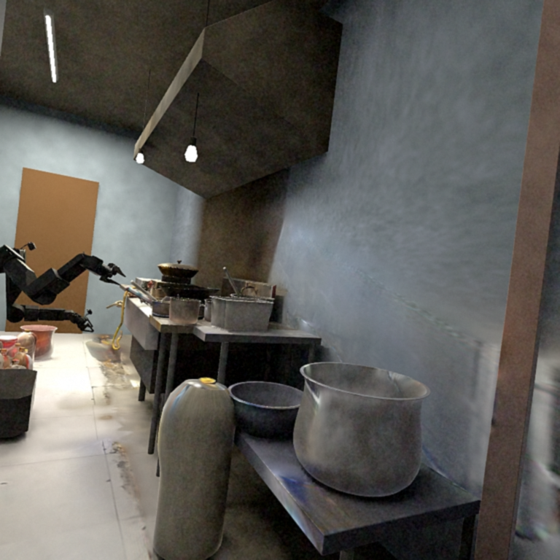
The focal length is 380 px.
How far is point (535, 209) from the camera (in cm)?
113.3
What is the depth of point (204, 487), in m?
1.379
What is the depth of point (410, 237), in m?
1.646
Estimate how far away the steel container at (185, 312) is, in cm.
195.2
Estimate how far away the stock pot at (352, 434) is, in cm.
117.6
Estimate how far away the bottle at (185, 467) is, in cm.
141.1
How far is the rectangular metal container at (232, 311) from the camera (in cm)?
203.1
